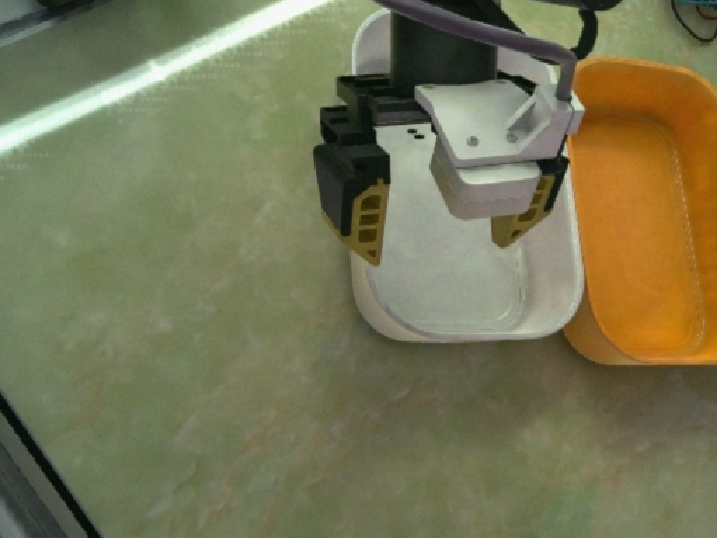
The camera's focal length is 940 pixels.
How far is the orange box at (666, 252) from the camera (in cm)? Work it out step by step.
Physical span: about 24.5 cm
Edges: (664, 365), (671, 64)
Span in the image = sqrt((671 - 664)^2 + (365 - 64)^2) = 301 px
Depth = focal length * physical span / span in the image = 940 * 24.5 / 301 = 76.5 cm
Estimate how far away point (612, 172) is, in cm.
78.7
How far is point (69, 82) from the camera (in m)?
0.629
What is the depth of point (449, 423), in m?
0.667
